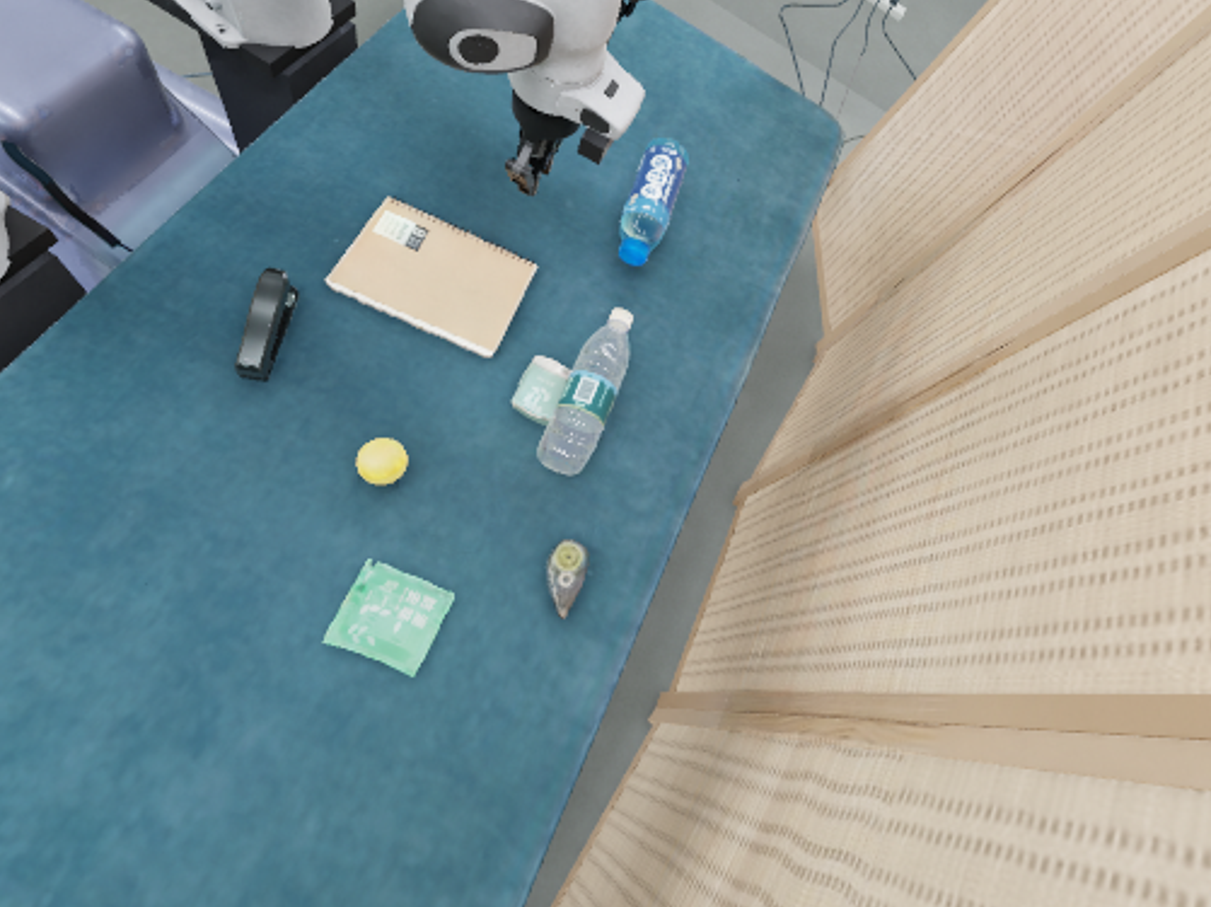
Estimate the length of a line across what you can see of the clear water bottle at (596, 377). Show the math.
True size ≈ 21.4 cm
Endpoints: (555, 471), (622, 321)
Apparent size = sqrt((622 - 555)^2 + (471 - 321)^2) = 164 px
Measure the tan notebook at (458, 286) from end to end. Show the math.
True size ≈ 21.4 cm
Endpoints: (356, 239), (514, 312)
Apparent size = sqrt((514 - 356)^2 + (312 - 239)^2) = 174 px
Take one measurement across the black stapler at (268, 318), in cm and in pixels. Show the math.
True size ≈ 12.6 cm
Endpoints: (248, 379), (284, 271)
Apparent size = sqrt((284 - 248)^2 + (379 - 271)^2) = 114 px
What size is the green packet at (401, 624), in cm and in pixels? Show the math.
True size ≈ 9.9 cm
Endpoints: (347, 597), (432, 640)
Apparent size = sqrt((432 - 347)^2 + (640 - 597)^2) = 95 px
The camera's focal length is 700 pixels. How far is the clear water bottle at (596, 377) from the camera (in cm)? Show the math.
Depth = focal length * true size / apparent size = 700 * 21.4 / 164 = 91.3 cm
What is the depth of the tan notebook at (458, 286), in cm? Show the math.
Depth = focal length * true size / apparent size = 700 * 21.4 / 174 = 86.1 cm
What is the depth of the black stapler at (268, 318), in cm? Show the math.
Depth = focal length * true size / apparent size = 700 * 12.6 / 114 = 77.4 cm
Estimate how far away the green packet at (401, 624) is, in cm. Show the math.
Depth = focal length * true size / apparent size = 700 * 9.9 / 95 = 72.9 cm
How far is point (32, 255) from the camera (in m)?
0.751
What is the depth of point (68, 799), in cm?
60.4
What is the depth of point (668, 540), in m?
0.880
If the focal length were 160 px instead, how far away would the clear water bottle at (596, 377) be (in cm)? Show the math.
Depth = focal length * true size / apparent size = 160 * 21.4 / 164 = 20.9 cm
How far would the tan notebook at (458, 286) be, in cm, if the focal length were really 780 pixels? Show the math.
Depth = focal length * true size / apparent size = 780 * 21.4 / 174 = 95.9 cm
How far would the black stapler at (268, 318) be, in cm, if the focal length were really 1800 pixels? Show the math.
Depth = focal length * true size / apparent size = 1800 * 12.6 / 114 = 198.9 cm
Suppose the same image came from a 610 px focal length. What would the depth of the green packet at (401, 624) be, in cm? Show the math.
Depth = focal length * true size / apparent size = 610 * 9.9 / 95 = 63.6 cm
